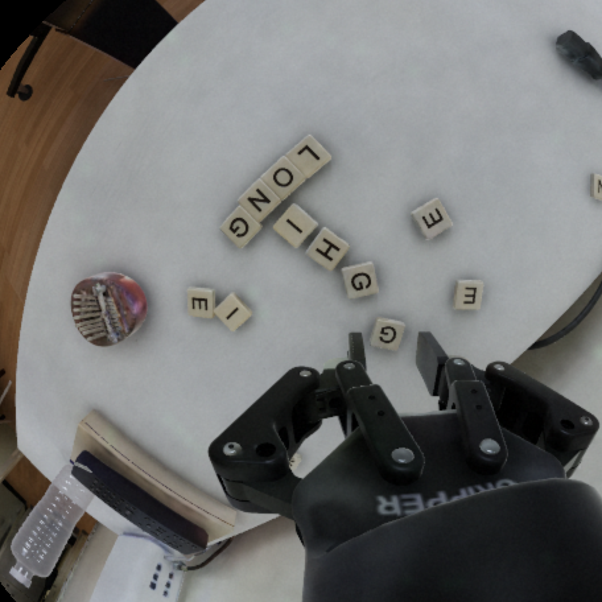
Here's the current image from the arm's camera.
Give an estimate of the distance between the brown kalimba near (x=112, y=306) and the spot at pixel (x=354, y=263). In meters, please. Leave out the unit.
0.162
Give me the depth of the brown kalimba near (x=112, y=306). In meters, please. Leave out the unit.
0.173
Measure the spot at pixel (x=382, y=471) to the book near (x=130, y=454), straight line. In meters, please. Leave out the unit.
0.279
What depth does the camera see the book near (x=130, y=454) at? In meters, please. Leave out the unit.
0.232
